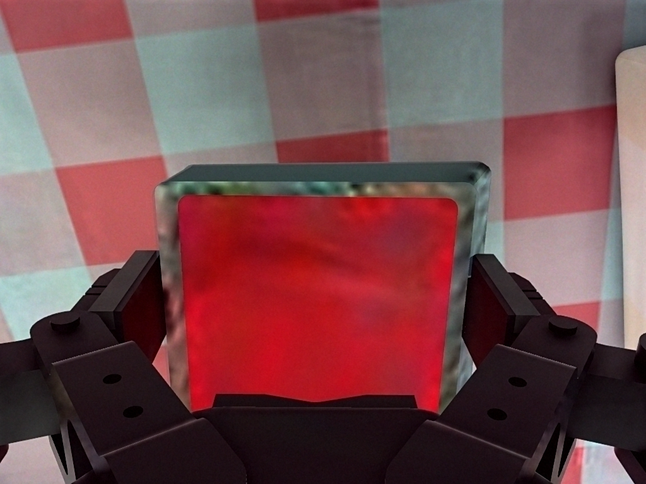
Is the point at (490, 411) at less than 1 inch from the camera?
A) Yes B) No
B) No
Compared with the point at (329, 100), is the point at (241, 409) closer to the camera?
A) No B) Yes
B) Yes
Checking: how far is the point at (193, 438) from my camera right now?
A) 1.2 inches B) 2.6 inches
B) 2.6 inches
Tell me the distance between the point at (193, 438) and the point at (373, 408).
A) 2.0 inches B) 1.2 inches C) 0.4 inches D) 0.7 inches
B) 1.2 inches
Of the point at (373, 408) and the point at (574, 463), which sits deeper in the scene?
A) the point at (574, 463) B) the point at (373, 408)
A) the point at (574, 463)
What is the direct line distance between the point at (329, 100) and the point at (241, 409)?
A) 2.6 inches B) 5.5 inches
B) 5.5 inches
Where along the depth axis is the point at (619, 175), counting from the camera?
A) 31.1 inches B) 59.4 inches C) 8.5 inches D) 16.3 inches
C) 8.5 inches
I'd like to know the distance between the point at (619, 175) and the point at (574, 463).
A) 5.7 inches B) 11.6 inches
A) 5.7 inches
